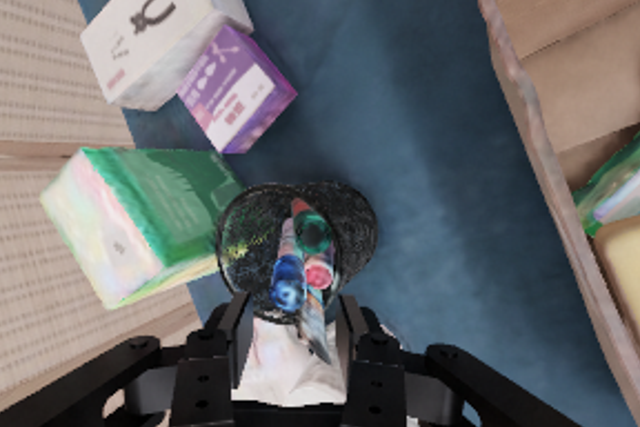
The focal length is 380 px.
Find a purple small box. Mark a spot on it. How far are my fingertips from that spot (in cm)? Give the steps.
Where the fingertips would meet: at (294, 323), depth ~ 15.3 cm
Purple small box: at (232, 85), depth ~ 28.2 cm
Ahead = object depth - fingertip depth = 28.2 - 15.3 = 12.9 cm
Right of the fingertips ~ -4.4 cm
Down from the fingertips ~ -15.1 cm
Straight-line distance = sqrt(ahead**2 + right**2 + down**2) = sqrt(12.9**2 + (-4.4)**2 + (-15.1)**2) = 20.3 cm
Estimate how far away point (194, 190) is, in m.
0.280
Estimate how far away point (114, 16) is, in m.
0.300
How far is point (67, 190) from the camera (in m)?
0.241
